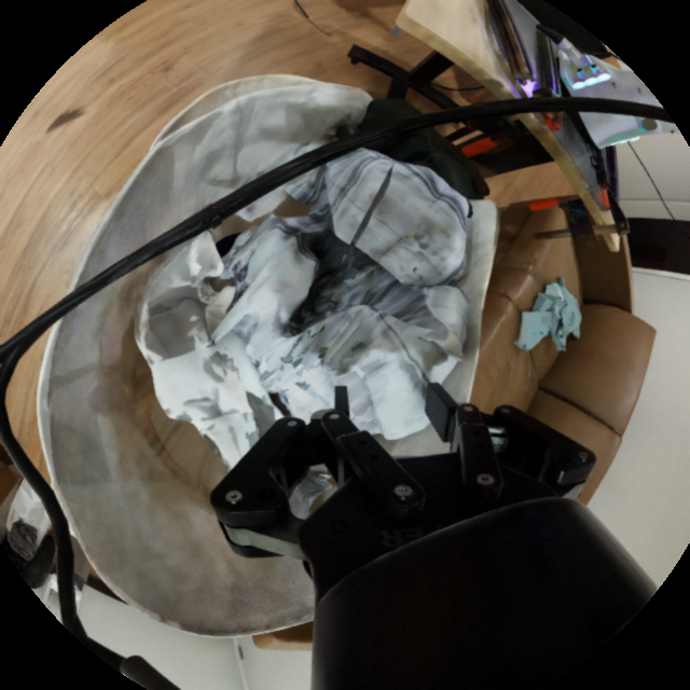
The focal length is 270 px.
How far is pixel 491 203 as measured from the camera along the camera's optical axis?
19.2 cm

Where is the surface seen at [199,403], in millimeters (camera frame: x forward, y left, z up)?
(191, 114, -46)

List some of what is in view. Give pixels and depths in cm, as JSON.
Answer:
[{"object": "teal shirt", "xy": [551, 311], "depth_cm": 72.5}]

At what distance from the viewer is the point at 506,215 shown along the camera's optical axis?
1.046 m

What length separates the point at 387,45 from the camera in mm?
766

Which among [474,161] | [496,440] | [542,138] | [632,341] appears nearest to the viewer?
[496,440]

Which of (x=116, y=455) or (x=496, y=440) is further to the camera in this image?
(x=116, y=455)

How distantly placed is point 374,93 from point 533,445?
4.446 ft

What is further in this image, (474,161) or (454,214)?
(474,161)

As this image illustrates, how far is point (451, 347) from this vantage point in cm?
17.1

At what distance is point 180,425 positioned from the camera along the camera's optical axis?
36.2cm

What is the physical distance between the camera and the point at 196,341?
20.1 cm

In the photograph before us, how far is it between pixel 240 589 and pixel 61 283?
1.100 meters

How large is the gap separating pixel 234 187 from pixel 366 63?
1.151m

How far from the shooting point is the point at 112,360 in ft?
0.696

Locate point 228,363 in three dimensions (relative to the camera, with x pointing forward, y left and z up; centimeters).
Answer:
(21.3, 9.7, -1.6)

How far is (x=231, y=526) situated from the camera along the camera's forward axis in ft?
0.211

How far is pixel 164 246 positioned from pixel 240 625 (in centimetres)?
24.2
